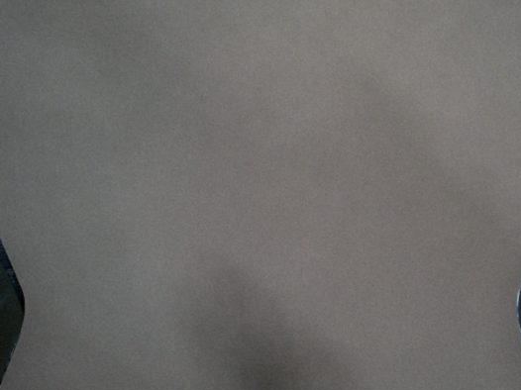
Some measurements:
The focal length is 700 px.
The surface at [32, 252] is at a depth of 15 cm.
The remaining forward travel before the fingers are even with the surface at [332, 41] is 6 cm.
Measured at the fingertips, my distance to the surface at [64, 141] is 7 cm.
